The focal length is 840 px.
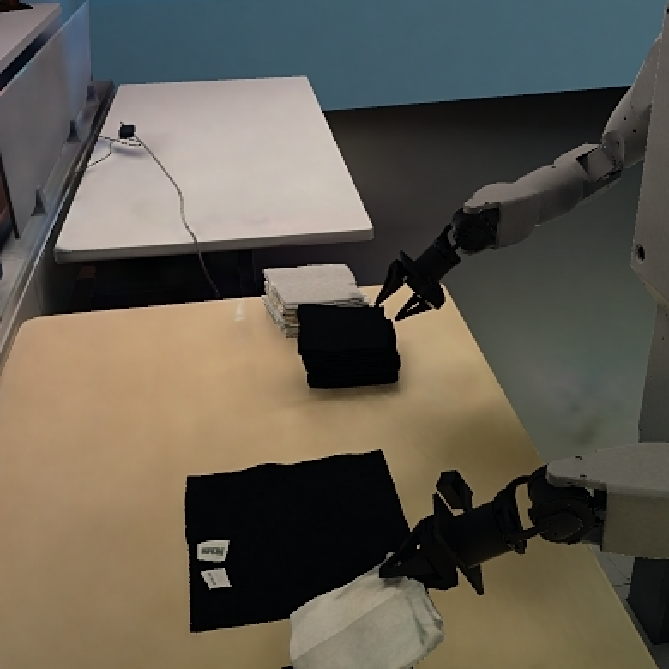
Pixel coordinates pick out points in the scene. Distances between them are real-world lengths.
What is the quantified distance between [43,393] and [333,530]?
66.3 centimetres

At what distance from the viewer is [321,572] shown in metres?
1.163

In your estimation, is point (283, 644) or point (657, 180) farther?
point (657, 180)

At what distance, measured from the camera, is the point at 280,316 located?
1.734 meters

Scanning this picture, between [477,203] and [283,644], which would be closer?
[283,644]

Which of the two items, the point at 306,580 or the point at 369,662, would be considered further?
the point at 306,580

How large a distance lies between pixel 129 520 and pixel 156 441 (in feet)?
0.626

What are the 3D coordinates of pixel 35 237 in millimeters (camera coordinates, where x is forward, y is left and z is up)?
(2083, 713, 233)

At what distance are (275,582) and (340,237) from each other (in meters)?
1.099

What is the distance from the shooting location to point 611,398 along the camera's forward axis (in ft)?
9.064

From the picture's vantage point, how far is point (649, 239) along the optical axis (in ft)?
4.206

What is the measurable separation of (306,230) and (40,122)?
2.602 ft

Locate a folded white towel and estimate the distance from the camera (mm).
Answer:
(402,616), 911 mm

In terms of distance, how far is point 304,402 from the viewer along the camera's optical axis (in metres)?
1.524

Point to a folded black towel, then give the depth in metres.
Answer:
(325,335), 1.548 metres

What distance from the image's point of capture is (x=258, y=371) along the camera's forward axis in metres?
1.622

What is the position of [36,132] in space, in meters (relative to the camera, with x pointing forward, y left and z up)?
(2.242, 0.766, 0.522)

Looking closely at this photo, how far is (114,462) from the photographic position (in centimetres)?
140.3

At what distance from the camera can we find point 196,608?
1.121 metres
